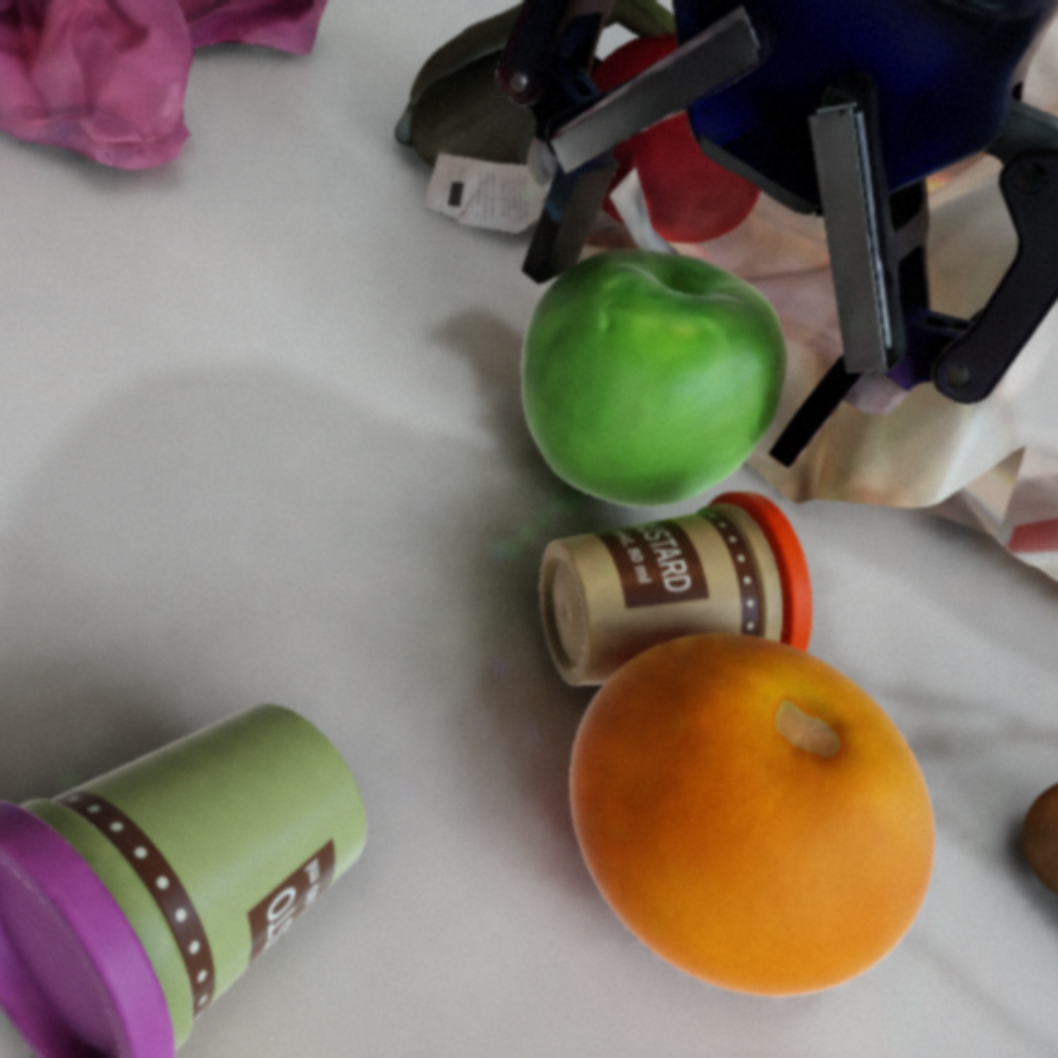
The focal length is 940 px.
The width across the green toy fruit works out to 7.3cm.
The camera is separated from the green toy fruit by 24.5cm.
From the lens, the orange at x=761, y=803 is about 16.8cm away.
